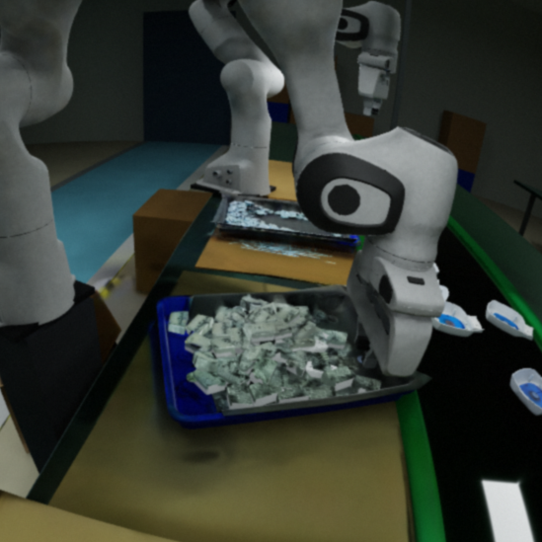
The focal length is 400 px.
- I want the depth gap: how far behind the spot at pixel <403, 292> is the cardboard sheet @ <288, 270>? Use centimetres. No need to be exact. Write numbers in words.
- thirty-seven centimetres
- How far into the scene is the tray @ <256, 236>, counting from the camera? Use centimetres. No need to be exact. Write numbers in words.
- eighty-seven centimetres
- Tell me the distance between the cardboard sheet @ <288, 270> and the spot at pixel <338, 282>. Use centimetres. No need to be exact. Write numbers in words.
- ten centimetres
